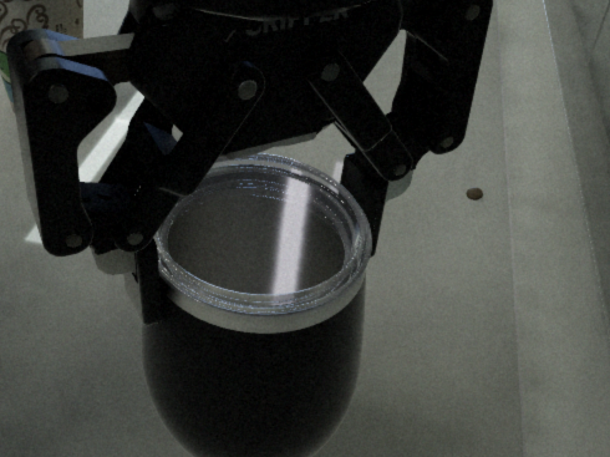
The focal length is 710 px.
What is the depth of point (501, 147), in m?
0.556
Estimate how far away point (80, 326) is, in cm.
40.5
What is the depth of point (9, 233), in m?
0.467
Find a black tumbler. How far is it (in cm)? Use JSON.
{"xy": [197, 353], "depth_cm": 23.8}
